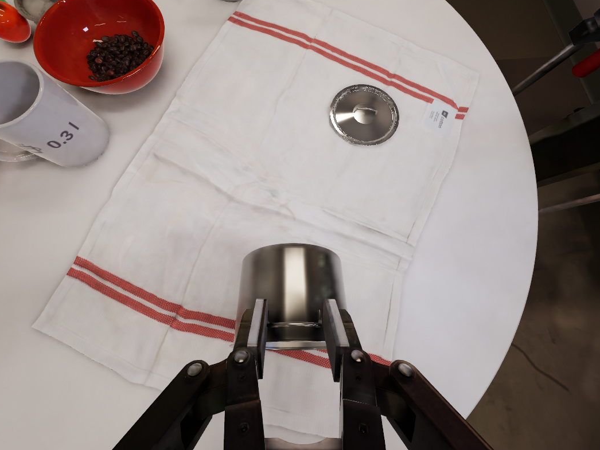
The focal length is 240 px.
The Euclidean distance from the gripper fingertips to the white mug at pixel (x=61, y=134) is 12.5 inches.
